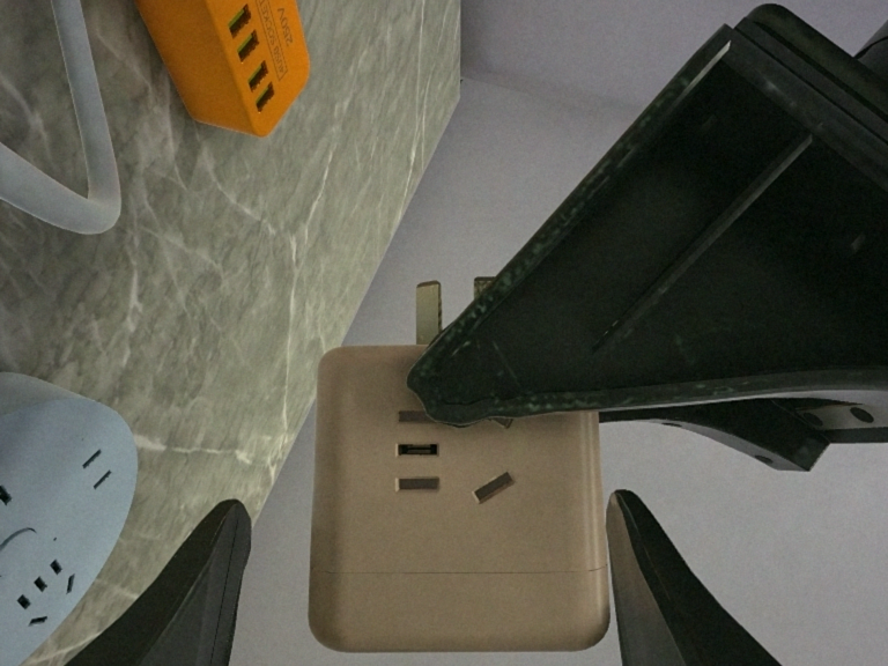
To reach the spot at (26, 601), the hand has to go left.
The vertical component of the spot at (4, 243)'s offset from the gripper axis, in the wrist image, is 5.9 centimetres up.
The spot at (78, 564) lies to the gripper's left.
The spot at (4, 243) is at a depth of 16.9 centimetres.
